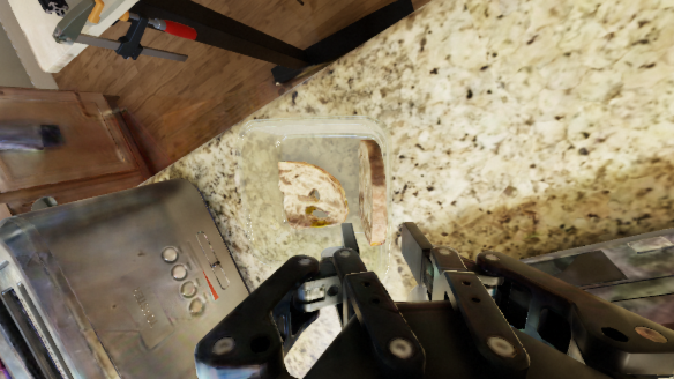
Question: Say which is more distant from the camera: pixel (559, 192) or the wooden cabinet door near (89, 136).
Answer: wooden cabinet door near (89, 136)

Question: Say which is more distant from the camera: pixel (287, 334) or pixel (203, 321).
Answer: pixel (203, 321)

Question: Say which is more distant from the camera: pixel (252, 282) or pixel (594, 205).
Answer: pixel (252, 282)

